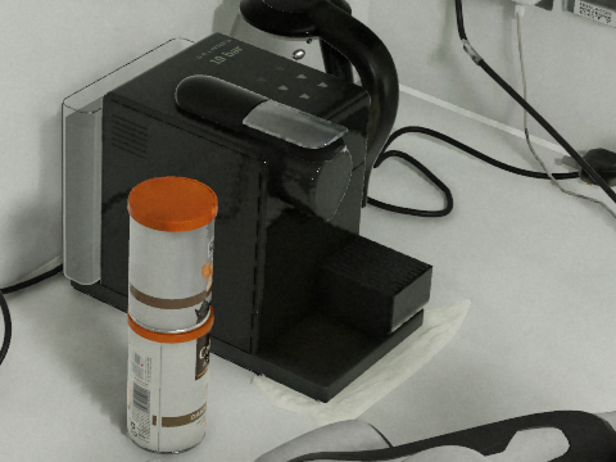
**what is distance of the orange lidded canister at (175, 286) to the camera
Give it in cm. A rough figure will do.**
185 cm

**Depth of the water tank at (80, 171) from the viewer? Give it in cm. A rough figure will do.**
206 cm

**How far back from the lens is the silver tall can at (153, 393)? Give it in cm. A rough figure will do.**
191 cm

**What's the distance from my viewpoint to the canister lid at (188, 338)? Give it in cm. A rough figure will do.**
188 cm

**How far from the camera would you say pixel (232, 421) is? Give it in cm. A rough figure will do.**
199 cm

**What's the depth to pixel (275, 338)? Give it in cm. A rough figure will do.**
206 cm

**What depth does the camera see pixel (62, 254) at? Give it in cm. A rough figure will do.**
213 cm

